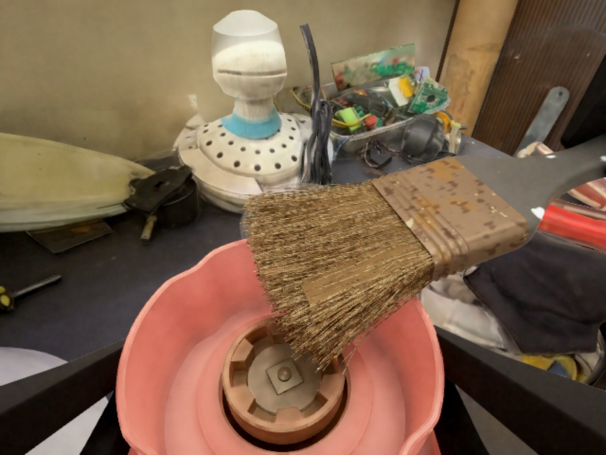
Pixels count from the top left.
<question>Compared with the black cylinder at pixel x=169, y=191, is the dark grey cable at pixel x=309, y=42 farther from the camera?</question>
<answer>No.</answer>
<question>Compared with the brown bristle brush at pixel x=344, y=283, is the long grey metal bar at pixel x=543, y=117 farther from the camera?</question>
<answer>Yes.</answer>
<question>Compared with the spot at x=207, y=344, is the spot at x=561, y=223 farther from the camera?</question>
<answer>Yes.</answer>
<question>Compared with the spot at x=26, y=147, is the spot at x=544, y=159 farther from the camera?</question>
<answer>No.</answer>
<question>Compared with the spot at x=200, y=183, is the spot at x=540, y=240 farther from the camera?</question>
<answer>No.</answer>
<question>I'd like the distance from the camera to the spot at x=92, y=183. I need it in m.</question>
<answer>About 0.362 m.</answer>
<question>Distance from the spot at x=544, y=159 to the long grey metal bar at pixel x=543, y=117? I need it in m.</question>
<answer>About 0.553 m.</answer>
<question>Give me the direct distance from the spot at x=561, y=223 to the black cylinder at pixel x=169, y=191. I need it in m.</question>
<answer>About 0.349 m.</answer>
